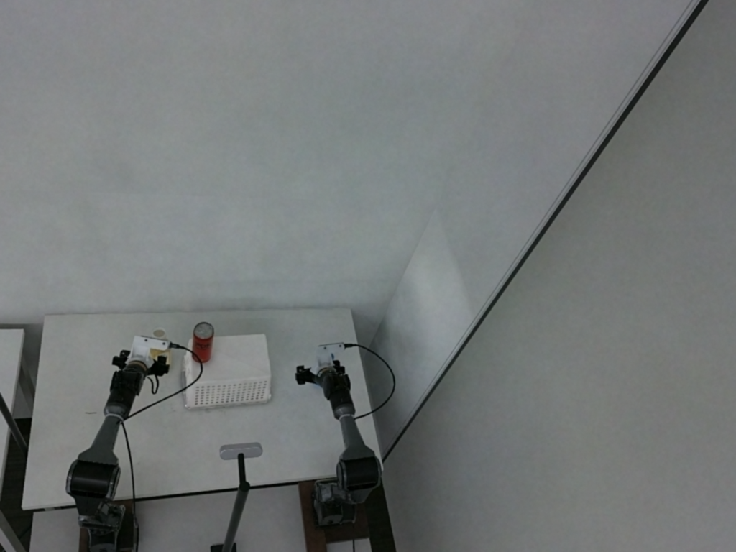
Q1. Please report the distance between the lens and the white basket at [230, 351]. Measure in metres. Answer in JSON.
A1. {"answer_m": 1.93}

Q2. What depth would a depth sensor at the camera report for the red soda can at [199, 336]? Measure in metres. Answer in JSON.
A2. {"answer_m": 1.78}

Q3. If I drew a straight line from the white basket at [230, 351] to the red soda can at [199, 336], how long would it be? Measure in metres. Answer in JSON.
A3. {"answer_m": 0.18}

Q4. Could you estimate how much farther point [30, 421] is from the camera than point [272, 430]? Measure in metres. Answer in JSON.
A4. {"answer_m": 0.55}

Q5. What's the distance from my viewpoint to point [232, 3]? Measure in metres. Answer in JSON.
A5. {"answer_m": 1.30}

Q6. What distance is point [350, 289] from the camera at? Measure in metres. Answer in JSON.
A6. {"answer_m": 2.23}

